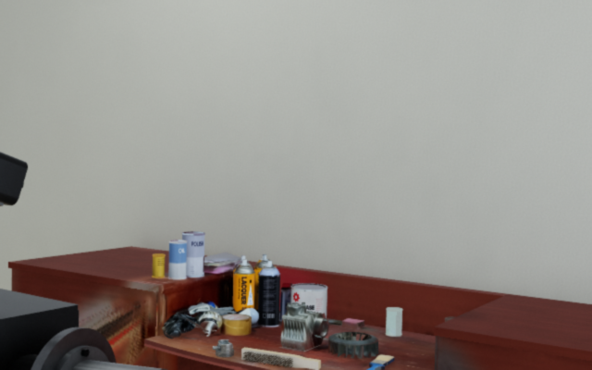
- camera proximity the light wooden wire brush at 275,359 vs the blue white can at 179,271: The light wooden wire brush.
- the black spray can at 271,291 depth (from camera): 8 feet.
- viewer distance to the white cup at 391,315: 8 feet.
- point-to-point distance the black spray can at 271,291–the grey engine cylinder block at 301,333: 1 foot.
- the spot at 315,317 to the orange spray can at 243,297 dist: 1 foot.
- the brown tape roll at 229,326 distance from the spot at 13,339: 4 feet.
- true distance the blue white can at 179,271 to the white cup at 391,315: 2 feet.
